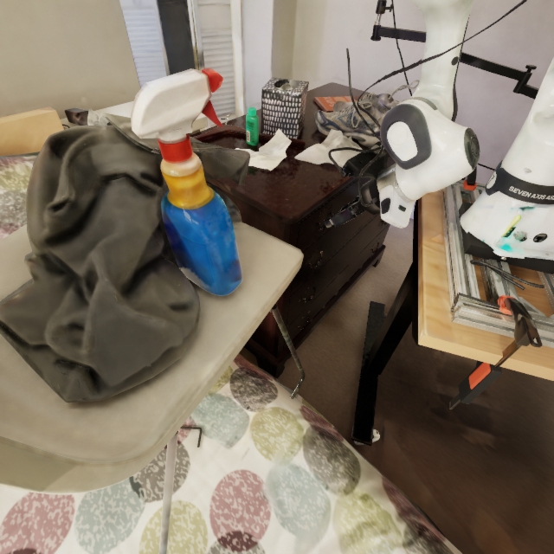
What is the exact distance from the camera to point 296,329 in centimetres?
119.7

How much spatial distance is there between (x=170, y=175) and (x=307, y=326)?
104.2 centimetres

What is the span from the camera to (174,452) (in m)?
0.380

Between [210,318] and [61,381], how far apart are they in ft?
0.600

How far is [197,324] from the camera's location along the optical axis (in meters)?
0.428

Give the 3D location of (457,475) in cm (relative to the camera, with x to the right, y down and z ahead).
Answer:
(61.0, 67.1, 107.9)

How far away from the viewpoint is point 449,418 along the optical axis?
3.966 feet

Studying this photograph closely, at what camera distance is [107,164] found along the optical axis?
1.216 feet

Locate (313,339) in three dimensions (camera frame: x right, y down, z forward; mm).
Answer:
(163, 278, 1418)

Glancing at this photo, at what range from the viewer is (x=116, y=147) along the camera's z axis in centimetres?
37.0

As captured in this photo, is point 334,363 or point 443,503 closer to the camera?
point 443,503

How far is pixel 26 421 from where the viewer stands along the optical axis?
345 mm

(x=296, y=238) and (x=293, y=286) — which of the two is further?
(x=293, y=286)

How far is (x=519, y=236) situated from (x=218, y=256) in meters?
0.602

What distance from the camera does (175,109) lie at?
0.966ft

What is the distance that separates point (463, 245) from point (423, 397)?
2.616ft

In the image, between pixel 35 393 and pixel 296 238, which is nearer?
pixel 35 393
